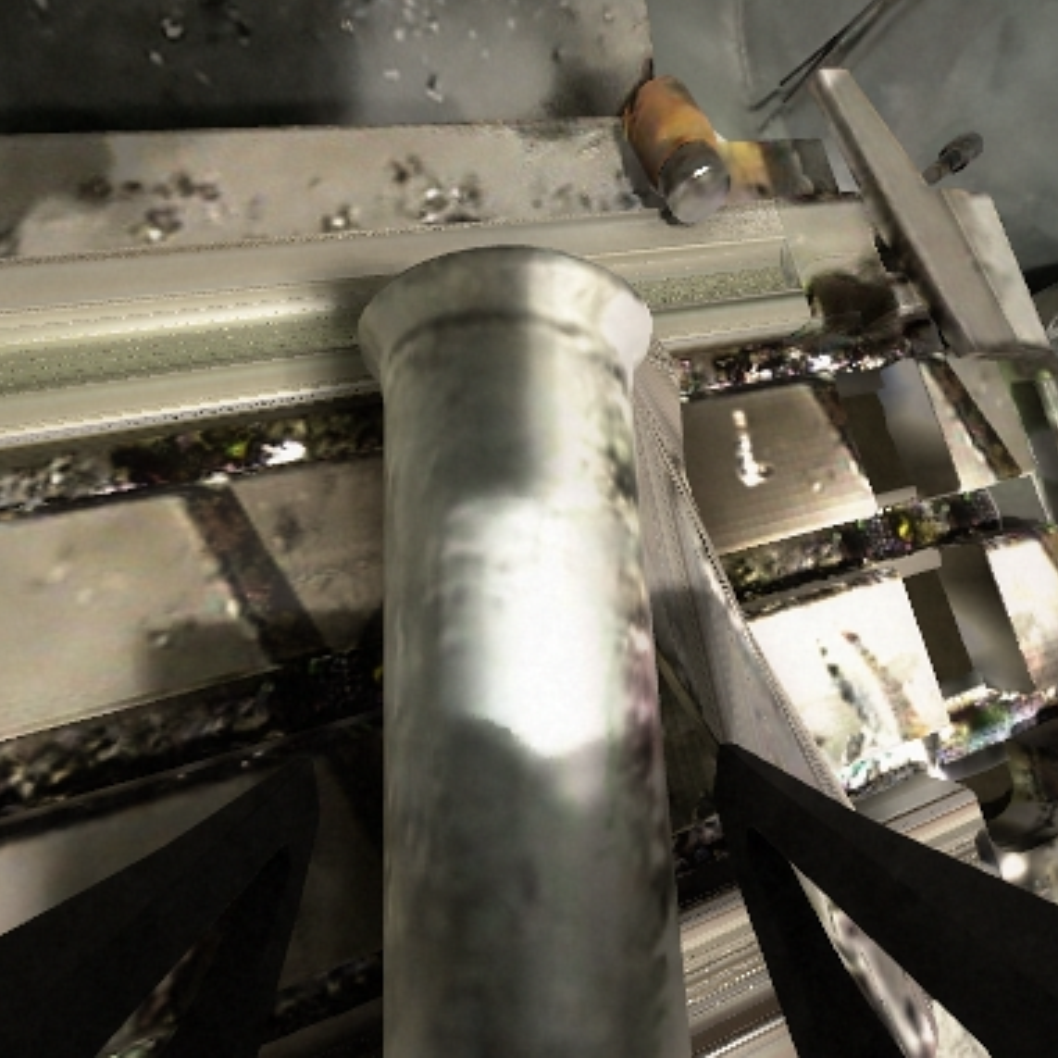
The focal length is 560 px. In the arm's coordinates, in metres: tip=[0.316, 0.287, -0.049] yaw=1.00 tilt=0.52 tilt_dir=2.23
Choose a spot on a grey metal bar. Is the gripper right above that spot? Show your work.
Grey metal bar: at (920, 220)
Going straight down, the gripper lands at: (501, 755)
Error right in the picture ≈ 0.138 m
Error up in the picture ≈ 0.153 m
Picture right, in the arm's axes = (cos(yaw), sin(yaw)) = (cos(1.00), sin(1.00)) = (0.540, 0.841)
Picture up, in the arm's axes = (-sin(yaw), cos(yaw)) = (-0.841, 0.540)
Move = error right × picture right + error up × picture up = 0.138 × (0.540, 0.841) + 0.153 × (-0.841, 0.540) = (-0.054, 0.199) m
New position = tip + move = (0.316, 0.287) + (-0.054, 0.199) = (0.262, 0.486) m
Length of the move = √((-0.054)² + 0.199²) = 0.206 m
Lined up (within 0.02 m)? 0.206 ≥ 0.02, so no
